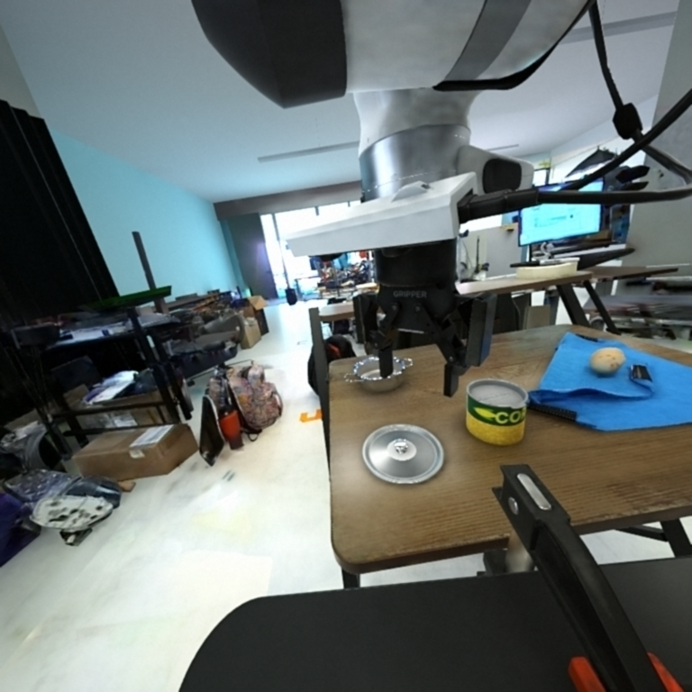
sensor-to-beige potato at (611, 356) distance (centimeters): 37
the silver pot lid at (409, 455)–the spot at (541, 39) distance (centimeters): 33
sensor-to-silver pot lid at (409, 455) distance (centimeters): 29
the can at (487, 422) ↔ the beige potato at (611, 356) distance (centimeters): 26
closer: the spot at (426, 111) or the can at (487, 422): spot at (426, 111)
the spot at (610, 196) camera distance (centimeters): 10
